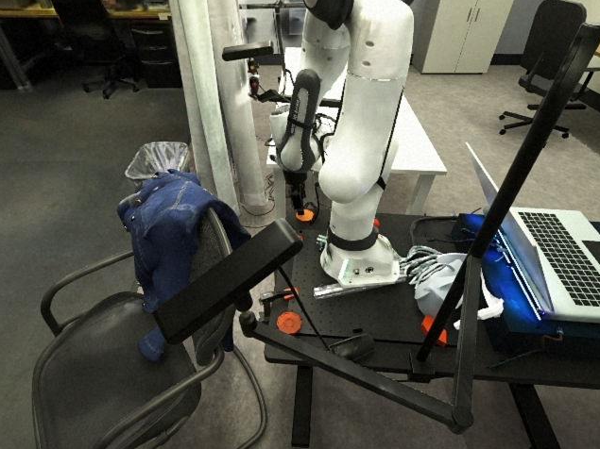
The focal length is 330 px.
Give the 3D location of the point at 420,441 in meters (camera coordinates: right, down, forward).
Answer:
(0.475, 0.863, 1.322)

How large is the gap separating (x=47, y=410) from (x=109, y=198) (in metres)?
1.73

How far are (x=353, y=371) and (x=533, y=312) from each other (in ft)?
2.10

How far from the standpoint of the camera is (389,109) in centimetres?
61.1

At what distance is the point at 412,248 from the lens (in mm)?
1035

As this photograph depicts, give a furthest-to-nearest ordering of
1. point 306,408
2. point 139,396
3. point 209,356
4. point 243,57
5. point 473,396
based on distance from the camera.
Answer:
1. point 473,396
2. point 306,408
3. point 243,57
4. point 139,396
5. point 209,356

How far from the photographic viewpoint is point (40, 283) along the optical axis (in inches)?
73.27

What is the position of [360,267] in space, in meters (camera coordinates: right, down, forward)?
(0.160, 0.114, 0.883)

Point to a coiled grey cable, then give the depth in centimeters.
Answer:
[428, 257], 99.1 centimeters

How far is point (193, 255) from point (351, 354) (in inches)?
19.05

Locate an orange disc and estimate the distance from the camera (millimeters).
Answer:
(291,324), 846 millimeters

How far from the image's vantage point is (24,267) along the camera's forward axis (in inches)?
76.52

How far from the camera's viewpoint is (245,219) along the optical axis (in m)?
2.29

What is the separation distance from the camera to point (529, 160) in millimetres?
408

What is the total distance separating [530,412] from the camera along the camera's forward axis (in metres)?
1.31

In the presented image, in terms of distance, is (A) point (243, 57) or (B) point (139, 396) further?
(A) point (243, 57)

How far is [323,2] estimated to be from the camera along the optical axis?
53.9 cm

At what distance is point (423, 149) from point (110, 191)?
7.268 ft

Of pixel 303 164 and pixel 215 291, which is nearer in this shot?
pixel 215 291
